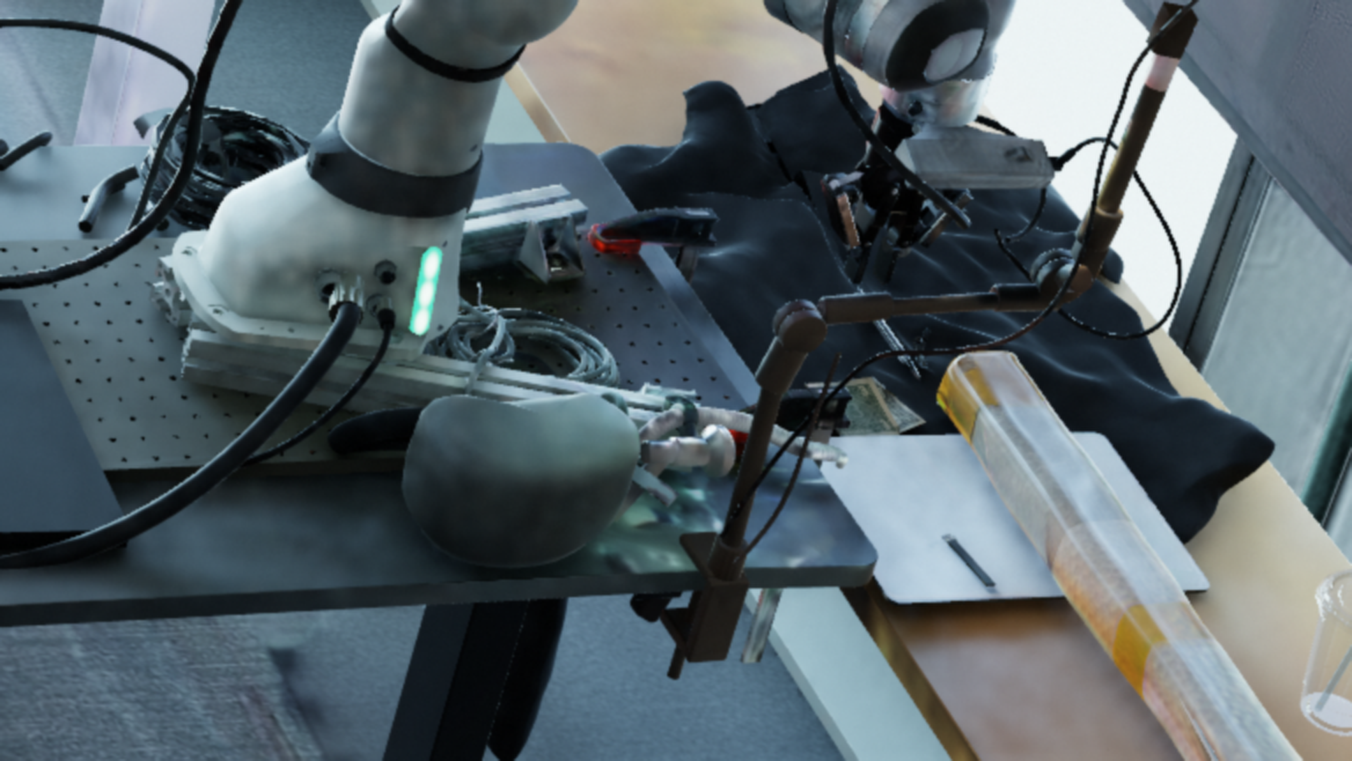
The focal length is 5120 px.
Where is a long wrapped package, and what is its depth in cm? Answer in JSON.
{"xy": [1113, 587], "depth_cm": 399.9}
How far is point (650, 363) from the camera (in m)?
4.05
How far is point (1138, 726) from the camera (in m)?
3.97
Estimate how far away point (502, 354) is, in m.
4.01
